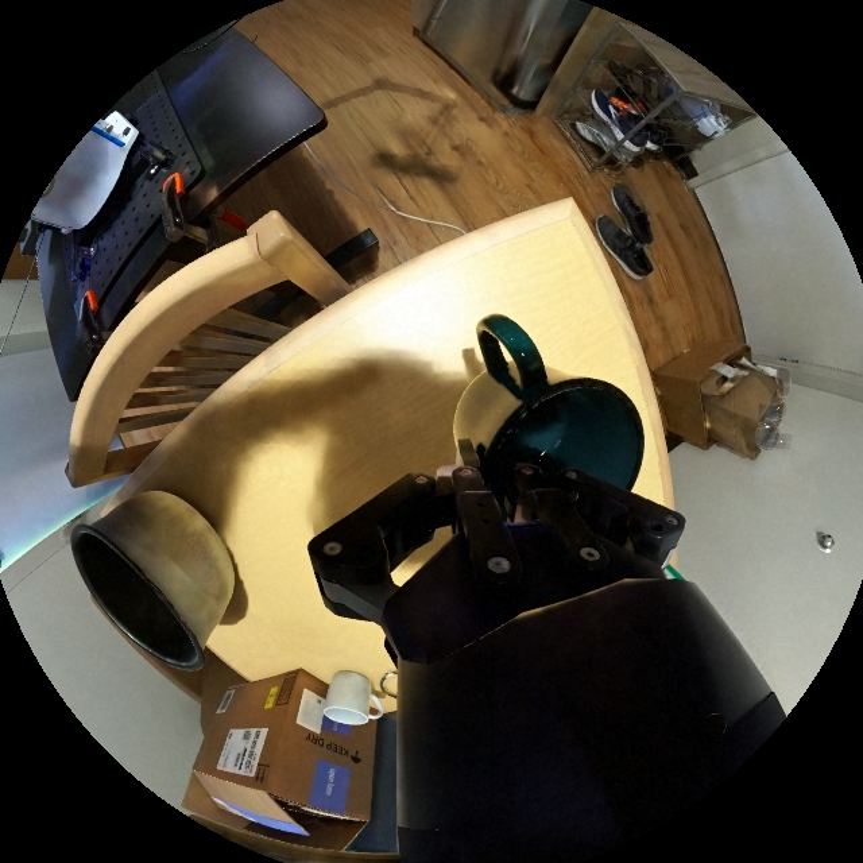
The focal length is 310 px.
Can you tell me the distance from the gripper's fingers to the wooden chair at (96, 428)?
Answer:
0.434m
